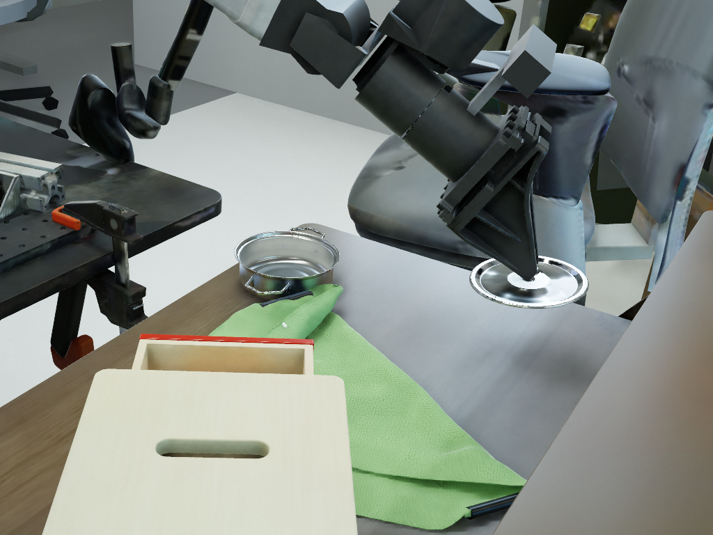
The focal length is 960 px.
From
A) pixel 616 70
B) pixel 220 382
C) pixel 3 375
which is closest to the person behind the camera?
pixel 220 382

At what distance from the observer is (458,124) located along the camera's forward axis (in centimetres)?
73.6

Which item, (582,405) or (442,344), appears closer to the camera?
(582,405)

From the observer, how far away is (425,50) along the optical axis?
2.332ft

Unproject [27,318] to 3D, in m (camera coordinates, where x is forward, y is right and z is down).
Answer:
(2.212, -0.758, 0.118)

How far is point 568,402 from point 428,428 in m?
0.13

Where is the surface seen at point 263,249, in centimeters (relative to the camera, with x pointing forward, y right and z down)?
(94.1, -9.1, -1.7)

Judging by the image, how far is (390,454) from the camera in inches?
26.98

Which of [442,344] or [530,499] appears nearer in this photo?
[530,499]

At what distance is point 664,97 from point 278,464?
126.8cm

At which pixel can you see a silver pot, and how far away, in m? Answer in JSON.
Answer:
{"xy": [276, 260], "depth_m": 0.950}

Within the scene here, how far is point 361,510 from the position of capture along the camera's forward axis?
63.7 centimetres

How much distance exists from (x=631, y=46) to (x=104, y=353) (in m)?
1.27

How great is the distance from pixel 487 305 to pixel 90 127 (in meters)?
0.51

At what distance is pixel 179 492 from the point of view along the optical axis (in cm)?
47.7

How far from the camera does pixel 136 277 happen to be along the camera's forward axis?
2424mm

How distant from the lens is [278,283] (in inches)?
34.15

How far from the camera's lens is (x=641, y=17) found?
1.71 meters
